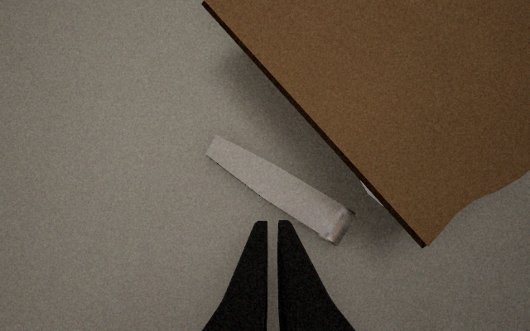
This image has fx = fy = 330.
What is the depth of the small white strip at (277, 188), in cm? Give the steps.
Physical size ≈ 6.7 cm
Edge pixels: (208, 147), (347, 230)
Size in the image = sqrt((347 - 208)^2 + (230 - 147)^2) = 162 px
Depth = focal length * physical size / size in the image = 330 * 6.7 / 162 = 13.6 cm
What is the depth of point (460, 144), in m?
0.095
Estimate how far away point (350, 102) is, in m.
0.104
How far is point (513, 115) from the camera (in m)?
0.091
